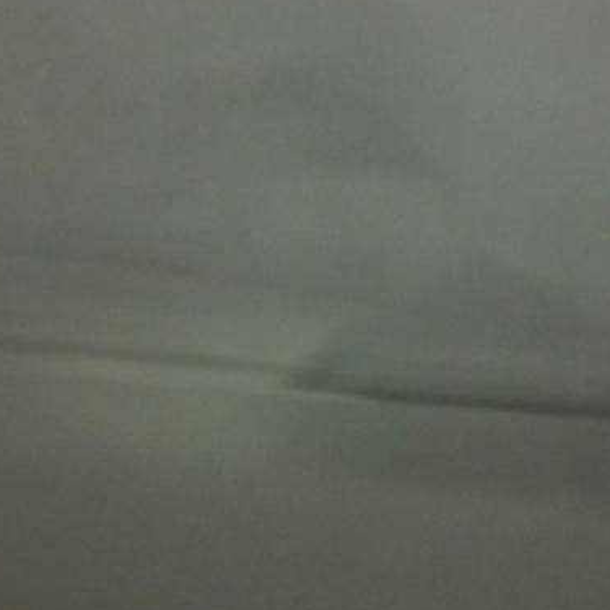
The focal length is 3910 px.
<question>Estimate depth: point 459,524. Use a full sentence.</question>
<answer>The photo places point 459,524 at a depth of 4.36 m.</answer>
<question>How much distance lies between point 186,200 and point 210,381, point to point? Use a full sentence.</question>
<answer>Going straight from point 186,200 to point 210,381 covers 0.25 m.</answer>
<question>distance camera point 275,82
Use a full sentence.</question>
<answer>Looking through the camera, point 275,82 is about 4.00 m away.</answer>
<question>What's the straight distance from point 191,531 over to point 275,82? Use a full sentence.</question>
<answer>The actual distance between point 191,531 and point 275,82 is close to 0.67 m.</answer>
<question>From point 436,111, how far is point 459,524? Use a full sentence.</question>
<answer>The actual distance between point 436,111 and point 459,524 is close to 0.58 m.</answer>
